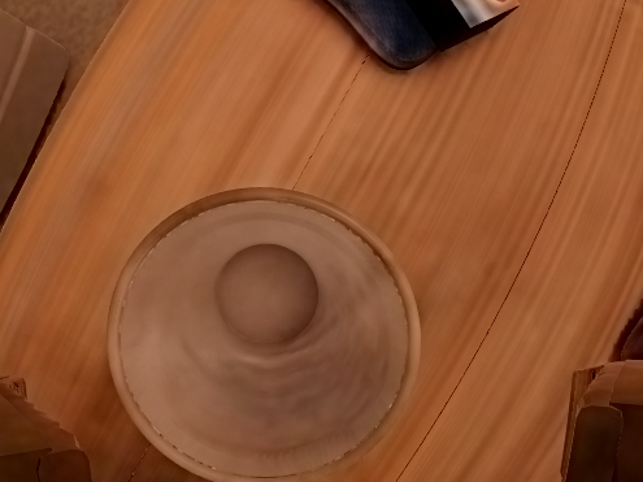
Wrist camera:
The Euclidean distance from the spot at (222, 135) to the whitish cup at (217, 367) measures 5.2 in.
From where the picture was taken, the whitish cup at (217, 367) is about 9.4 in away.
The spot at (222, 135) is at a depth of 11.3 in.
